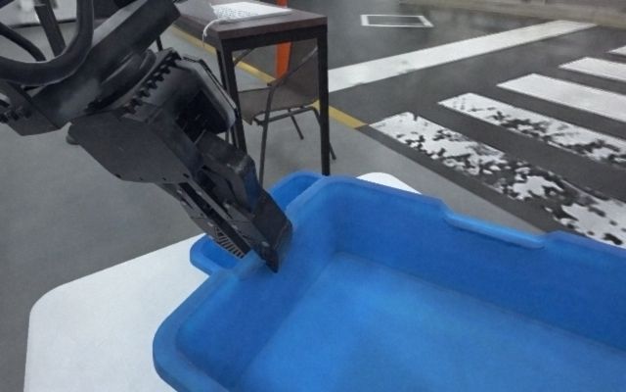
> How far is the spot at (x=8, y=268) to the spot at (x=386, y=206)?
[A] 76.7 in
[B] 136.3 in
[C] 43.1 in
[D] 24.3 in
A
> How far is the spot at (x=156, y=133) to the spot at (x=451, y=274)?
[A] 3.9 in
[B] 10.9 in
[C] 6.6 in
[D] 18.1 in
B
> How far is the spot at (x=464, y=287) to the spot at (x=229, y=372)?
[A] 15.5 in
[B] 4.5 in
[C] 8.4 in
C
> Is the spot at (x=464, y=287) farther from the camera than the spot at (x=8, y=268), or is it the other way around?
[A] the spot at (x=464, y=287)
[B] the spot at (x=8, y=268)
B
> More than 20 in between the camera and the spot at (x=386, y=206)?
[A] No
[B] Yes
A
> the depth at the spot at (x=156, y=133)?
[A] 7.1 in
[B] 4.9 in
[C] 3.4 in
A
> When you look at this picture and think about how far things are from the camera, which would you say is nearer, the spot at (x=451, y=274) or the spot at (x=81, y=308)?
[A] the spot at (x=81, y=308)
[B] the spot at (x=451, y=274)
B
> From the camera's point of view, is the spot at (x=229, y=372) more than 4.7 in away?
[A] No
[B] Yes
B
